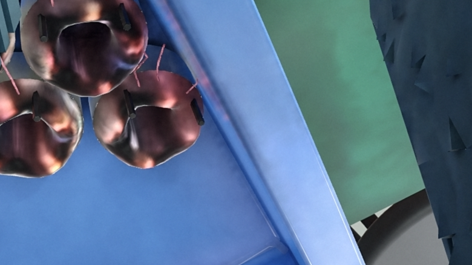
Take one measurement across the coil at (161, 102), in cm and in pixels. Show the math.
True size ≈ 3.6 cm
Edge pixels: (107, 150), (192, 75)
Size in pixels = √((192 - 107)² + (150 - 75)²) = 113 px
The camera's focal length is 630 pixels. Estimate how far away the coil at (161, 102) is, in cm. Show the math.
Depth = focal length × true size / size in pixels = 630 × 3.6 / 113 = 20.1 cm
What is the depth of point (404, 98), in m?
0.063
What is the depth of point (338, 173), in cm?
27.2
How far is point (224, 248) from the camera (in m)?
0.278
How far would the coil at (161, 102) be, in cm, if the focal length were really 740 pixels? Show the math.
Depth = focal length × true size / size in pixels = 740 × 3.6 / 113 = 23.6 cm
